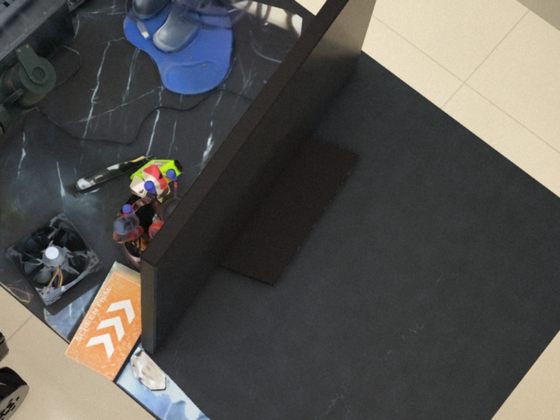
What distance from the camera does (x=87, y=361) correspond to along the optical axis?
216.1cm

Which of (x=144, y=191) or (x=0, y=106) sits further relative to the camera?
(x=144, y=191)

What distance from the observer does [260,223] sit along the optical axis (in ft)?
7.54

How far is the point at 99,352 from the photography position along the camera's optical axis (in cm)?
217.0

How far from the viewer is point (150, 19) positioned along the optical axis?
8.073 feet

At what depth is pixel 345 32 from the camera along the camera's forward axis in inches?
84.41

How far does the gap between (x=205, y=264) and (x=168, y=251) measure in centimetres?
34.7

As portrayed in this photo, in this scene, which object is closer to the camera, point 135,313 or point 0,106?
point 0,106

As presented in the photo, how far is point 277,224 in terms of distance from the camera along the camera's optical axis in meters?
2.30

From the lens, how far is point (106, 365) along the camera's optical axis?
85.09 inches

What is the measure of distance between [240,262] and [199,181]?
442 mm

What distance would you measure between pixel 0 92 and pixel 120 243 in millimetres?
512

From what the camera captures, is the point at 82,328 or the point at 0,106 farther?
the point at 82,328

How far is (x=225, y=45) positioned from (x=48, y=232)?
20.84 inches

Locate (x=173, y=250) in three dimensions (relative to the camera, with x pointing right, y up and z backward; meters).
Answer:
(-0.159, -0.060, -1.830)

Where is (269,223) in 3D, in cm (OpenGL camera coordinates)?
(-2.0, -2.5, -230.1)

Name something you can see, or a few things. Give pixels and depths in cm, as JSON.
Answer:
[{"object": "gray mouse", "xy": [170, 38], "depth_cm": 242.1}, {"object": "black cooling fan", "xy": [72, 251], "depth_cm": 224.2}, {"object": "black monitor", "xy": [284, 189], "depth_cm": 233.1}]

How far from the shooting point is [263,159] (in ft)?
6.88
